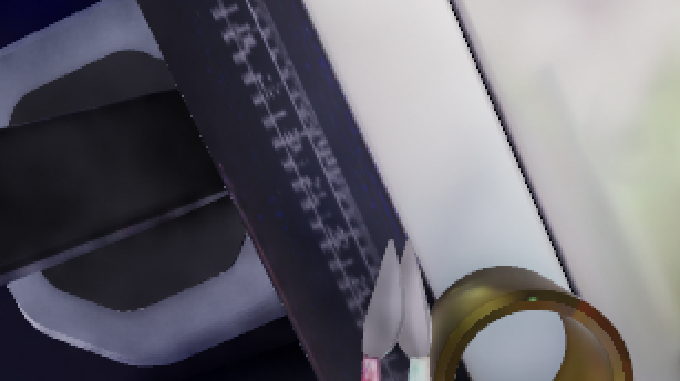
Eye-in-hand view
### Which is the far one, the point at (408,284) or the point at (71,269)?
The point at (71,269)

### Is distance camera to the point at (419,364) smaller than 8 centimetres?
No

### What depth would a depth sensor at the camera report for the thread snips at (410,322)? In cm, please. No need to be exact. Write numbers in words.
Fourteen centimetres

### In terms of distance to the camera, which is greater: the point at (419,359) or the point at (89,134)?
The point at (89,134)

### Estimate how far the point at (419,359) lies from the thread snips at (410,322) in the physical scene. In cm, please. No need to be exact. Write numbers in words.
One centimetre

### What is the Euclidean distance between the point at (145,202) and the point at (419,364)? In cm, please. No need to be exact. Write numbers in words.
Forty-four centimetres

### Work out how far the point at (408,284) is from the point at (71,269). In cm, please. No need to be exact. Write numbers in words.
Sixty-three centimetres

